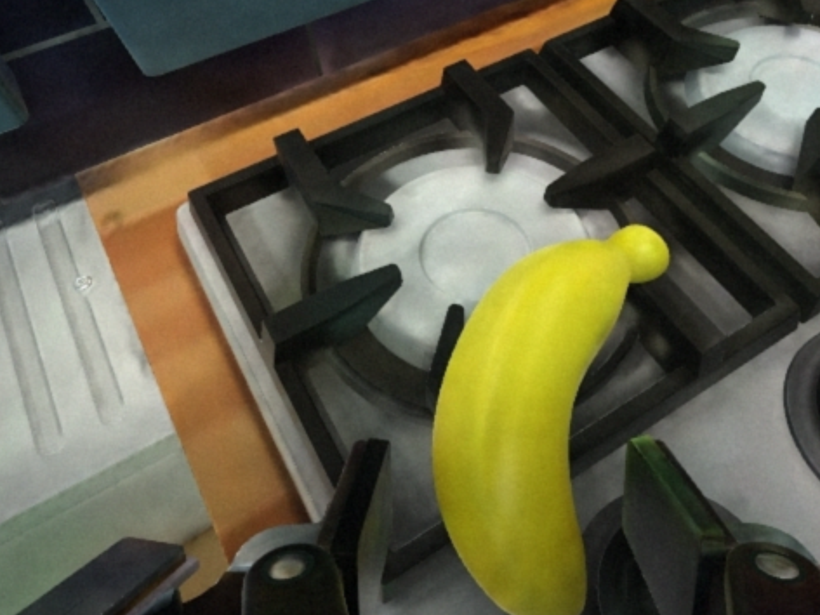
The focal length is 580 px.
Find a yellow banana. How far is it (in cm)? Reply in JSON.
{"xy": [527, 529], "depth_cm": 10.1}
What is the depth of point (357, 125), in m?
0.201
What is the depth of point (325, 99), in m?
0.241
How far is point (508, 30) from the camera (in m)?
0.264
